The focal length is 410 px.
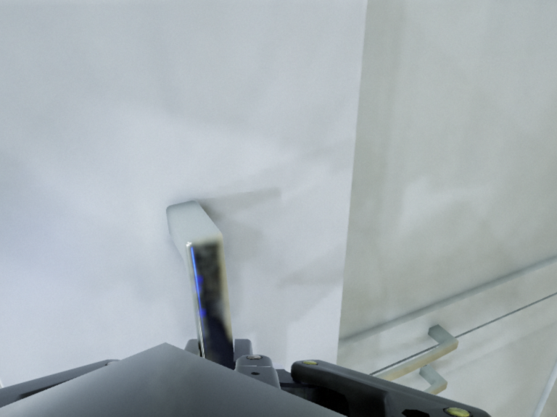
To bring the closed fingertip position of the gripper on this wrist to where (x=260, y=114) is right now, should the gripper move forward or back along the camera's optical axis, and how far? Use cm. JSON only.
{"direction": "back", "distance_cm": 1.8}

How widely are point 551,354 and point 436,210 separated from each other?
467mm

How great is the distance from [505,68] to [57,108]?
370 millimetres

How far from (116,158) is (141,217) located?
0.025 metres

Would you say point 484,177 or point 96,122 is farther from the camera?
point 484,177

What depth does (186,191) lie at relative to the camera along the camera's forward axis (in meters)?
0.158

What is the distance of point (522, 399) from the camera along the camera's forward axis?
729 mm

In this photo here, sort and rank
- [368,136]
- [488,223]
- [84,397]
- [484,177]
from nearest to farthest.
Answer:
[84,397]
[368,136]
[484,177]
[488,223]

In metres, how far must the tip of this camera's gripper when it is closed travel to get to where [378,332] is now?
0.296

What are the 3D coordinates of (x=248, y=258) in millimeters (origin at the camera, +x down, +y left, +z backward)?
(23, 14, -187)

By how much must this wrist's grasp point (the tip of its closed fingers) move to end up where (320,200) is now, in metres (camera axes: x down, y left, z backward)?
(-0.071, -0.044, -0.015)

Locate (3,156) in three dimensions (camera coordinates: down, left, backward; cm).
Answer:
(-1.7, 8.6, -12.3)

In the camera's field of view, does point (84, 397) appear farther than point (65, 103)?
No

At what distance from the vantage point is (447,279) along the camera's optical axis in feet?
1.538

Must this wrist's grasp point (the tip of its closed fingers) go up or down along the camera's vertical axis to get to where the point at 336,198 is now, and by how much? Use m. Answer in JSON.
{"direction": "up", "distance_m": 0.072}

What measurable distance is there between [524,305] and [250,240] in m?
0.513

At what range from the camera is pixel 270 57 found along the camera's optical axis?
6.00 inches

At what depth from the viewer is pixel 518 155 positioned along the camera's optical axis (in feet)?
1.418

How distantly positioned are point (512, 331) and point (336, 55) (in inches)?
21.69

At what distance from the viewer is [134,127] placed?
0.139 m

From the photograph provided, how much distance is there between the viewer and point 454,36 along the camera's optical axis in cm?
33.0

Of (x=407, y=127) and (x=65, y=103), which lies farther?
(x=407, y=127)

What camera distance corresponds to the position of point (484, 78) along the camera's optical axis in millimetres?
364

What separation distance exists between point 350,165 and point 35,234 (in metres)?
0.132

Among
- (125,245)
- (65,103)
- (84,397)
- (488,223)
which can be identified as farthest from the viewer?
(488,223)

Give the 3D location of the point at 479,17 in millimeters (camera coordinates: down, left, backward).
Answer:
(-148, -154, -333)

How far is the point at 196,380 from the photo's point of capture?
0.043m
